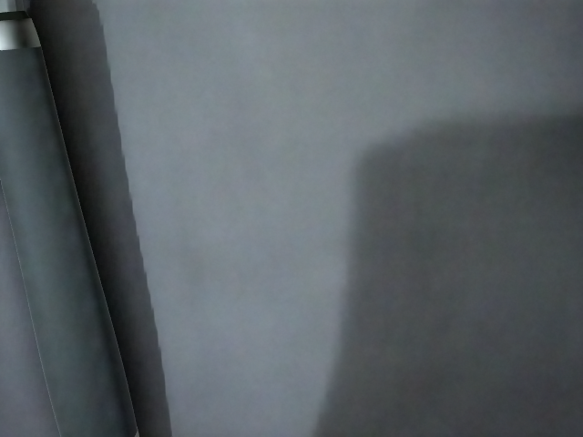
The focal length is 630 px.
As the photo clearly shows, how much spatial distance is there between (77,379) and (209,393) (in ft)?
0.091

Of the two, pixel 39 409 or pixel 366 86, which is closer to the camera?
pixel 366 86

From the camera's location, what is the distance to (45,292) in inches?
4.44

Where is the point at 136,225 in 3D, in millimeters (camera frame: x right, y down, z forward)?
(-30, 1, 120)

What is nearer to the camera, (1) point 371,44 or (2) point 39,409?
(1) point 371,44

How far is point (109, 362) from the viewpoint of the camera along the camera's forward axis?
119 millimetres

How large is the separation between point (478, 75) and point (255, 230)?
5.0 centimetres

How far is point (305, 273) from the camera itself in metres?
0.124

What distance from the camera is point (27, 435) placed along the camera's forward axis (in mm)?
135

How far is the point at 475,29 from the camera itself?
0.110m

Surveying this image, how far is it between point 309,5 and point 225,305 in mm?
59

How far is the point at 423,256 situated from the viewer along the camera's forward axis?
0.406ft

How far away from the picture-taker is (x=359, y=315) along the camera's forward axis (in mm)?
128

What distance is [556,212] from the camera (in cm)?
12.1

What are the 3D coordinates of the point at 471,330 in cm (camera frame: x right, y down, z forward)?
(3.7, 2.3, 12.9)

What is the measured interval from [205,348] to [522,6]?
0.288 ft

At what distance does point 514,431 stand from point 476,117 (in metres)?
0.070

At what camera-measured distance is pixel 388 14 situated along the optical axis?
10.9 centimetres

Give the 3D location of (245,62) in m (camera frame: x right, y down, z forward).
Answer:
(-0.008, -0.027, 0.111)

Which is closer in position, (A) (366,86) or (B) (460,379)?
(A) (366,86)

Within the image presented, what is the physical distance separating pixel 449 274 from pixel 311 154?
0.121 ft
